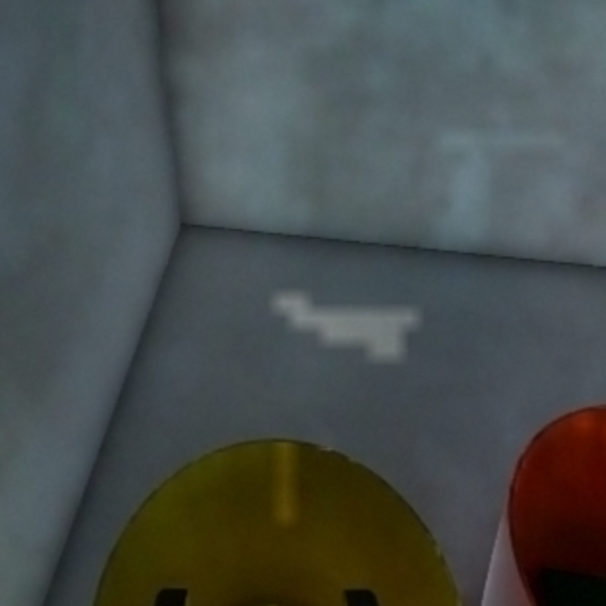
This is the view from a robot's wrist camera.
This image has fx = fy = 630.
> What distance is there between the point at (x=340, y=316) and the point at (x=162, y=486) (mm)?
~157 mm
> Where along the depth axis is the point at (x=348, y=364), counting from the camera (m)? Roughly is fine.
Its depth is about 0.29 m.
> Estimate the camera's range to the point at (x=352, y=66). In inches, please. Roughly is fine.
I'd estimate 10 in.
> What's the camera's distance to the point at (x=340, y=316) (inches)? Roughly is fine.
About 12 in.
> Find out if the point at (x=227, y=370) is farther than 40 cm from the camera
no
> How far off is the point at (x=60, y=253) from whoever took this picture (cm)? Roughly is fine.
Roughly 19 cm.
